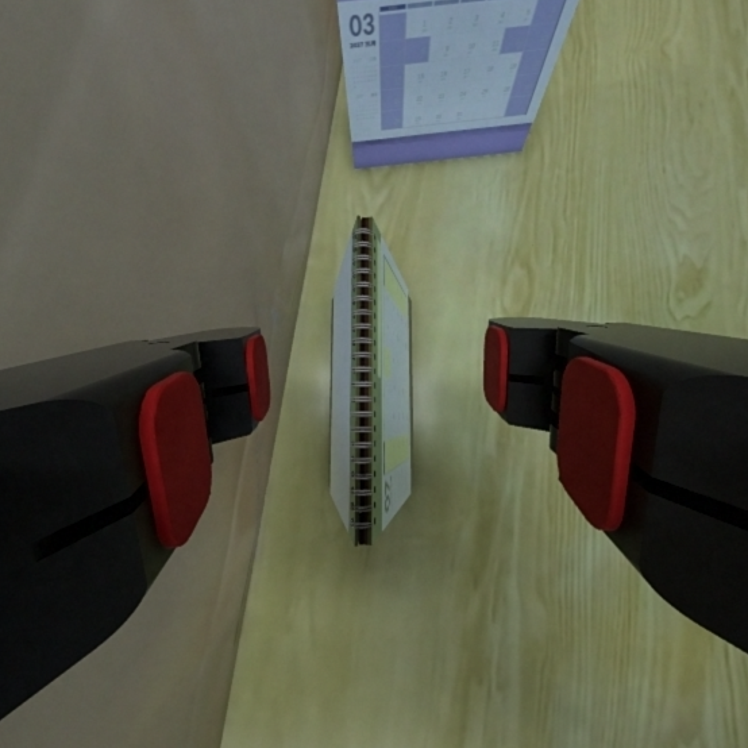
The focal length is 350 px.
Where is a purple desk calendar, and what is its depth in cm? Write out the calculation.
Location: (454, 88)
Endpoints: (343, 53), (566, 30)
Apparent span = sqrt((566 - 343)^2 + (53 - 30)^2) = 224 px
True span ≈ 19.0 cm
Depth = focal length * true span / apparent span = 350 * 19.0 / 224 = 29.7 cm
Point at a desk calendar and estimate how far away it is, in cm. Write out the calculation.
Location: (362, 380)
Endpoints: (371, 217), (371, 545)
Apparent span = 545 - 217 = 328 px
True span ≈ 19.0 cm
Depth = focal length * true span / apparent span = 350 * 19.0 / 328 = 20.3 cm
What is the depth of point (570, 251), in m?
0.38
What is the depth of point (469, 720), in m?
0.32
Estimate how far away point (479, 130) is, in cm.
37.0
